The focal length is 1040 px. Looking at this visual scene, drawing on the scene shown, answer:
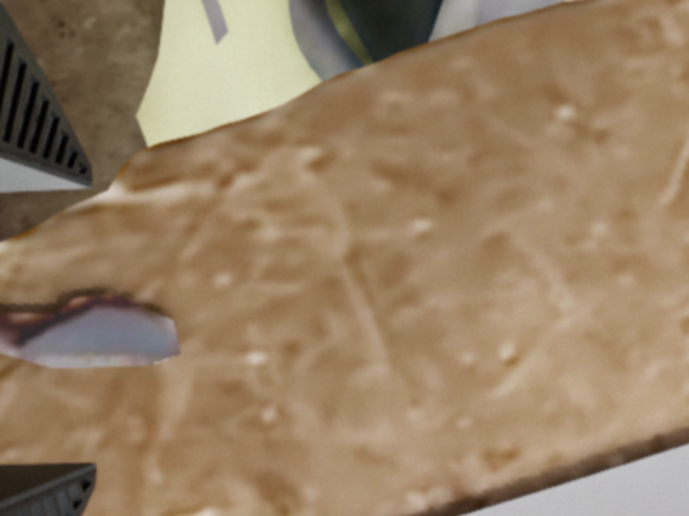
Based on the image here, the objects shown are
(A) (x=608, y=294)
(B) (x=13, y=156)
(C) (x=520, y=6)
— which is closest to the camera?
(B) (x=13, y=156)

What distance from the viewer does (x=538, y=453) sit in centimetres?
26.0

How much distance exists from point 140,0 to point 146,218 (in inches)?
31.95

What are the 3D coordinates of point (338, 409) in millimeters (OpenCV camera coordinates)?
(-1, 38, 263)

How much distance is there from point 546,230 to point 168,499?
0.117 metres

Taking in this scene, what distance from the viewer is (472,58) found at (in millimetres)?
267

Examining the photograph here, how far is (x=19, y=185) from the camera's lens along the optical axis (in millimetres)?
199

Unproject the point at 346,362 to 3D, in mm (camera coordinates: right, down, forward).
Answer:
(0, 26, 264)

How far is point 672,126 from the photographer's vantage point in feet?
0.863

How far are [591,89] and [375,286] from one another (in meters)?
0.075

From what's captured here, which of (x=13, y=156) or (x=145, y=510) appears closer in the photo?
(x=13, y=156)

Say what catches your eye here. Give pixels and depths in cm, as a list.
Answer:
- grey snippet [213, 10]: 94.3 cm

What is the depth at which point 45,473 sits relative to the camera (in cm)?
19.2

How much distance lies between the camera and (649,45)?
0.868 ft

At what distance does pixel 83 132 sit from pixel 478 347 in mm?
827

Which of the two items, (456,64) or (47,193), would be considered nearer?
(456,64)

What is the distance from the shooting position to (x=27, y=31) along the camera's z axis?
3.383 ft

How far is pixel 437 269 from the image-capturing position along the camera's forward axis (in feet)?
0.866
